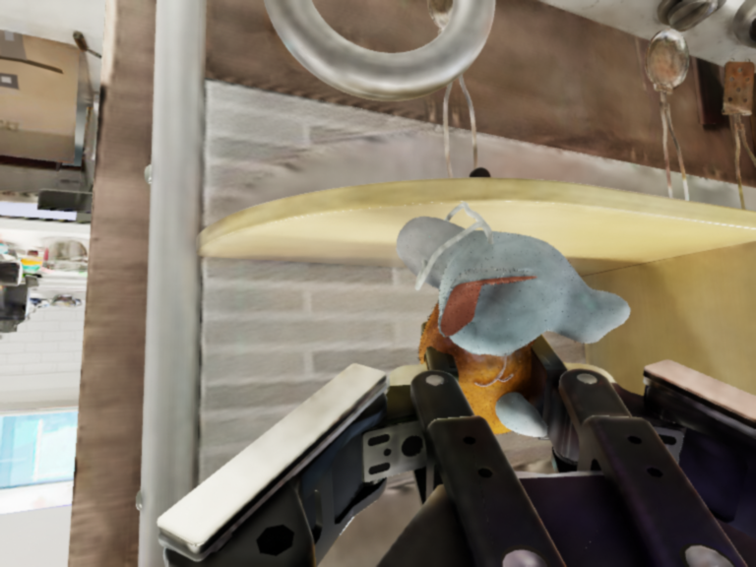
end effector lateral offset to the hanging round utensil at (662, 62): right 7.5 inches
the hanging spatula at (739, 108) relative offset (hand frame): right 10.9 inches; up 3.1 inches; forward 11.8 inches
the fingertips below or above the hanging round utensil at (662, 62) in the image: below
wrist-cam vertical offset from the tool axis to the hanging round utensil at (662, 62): up 4.4 inches
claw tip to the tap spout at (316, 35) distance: 5.1 inches
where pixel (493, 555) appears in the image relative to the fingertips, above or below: below
